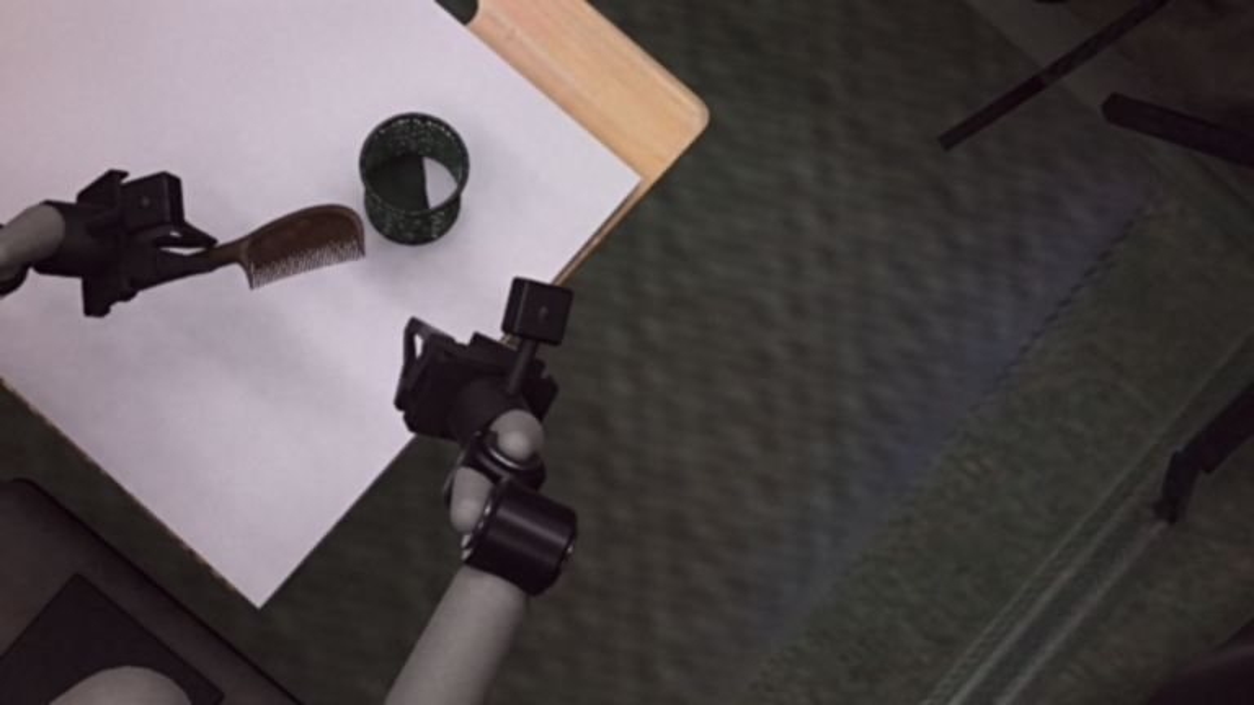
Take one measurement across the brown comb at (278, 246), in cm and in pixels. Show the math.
Actual size: about 4.3 cm
Edges: (271, 220), (285, 271)
Size in the image = sqrt((285 - 271)^2 + (271 - 220)^2) = 53 px
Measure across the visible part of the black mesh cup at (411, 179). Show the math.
Actual size: about 8.6 cm
Edges: (361, 179), (466, 179)
Size in the image = 466 - 361 = 105 px
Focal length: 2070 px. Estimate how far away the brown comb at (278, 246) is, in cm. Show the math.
Distance from the camera = focal length * actual size / size in the image = 2070 * 4.3 / 53 = 167.9 cm
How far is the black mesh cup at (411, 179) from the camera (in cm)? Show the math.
Distance from the camera = focal length * actual size / size in the image = 2070 * 8.6 / 105 = 169.5 cm
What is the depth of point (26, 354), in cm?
172.9
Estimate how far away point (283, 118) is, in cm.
180.1
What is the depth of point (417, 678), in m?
1.36
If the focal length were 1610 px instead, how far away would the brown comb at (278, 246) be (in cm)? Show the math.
Distance from the camera = focal length * actual size / size in the image = 1610 * 4.3 / 53 = 130.6 cm
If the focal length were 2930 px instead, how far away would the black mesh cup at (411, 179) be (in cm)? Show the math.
Distance from the camera = focal length * actual size / size in the image = 2930 * 8.6 / 105 = 240.0 cm
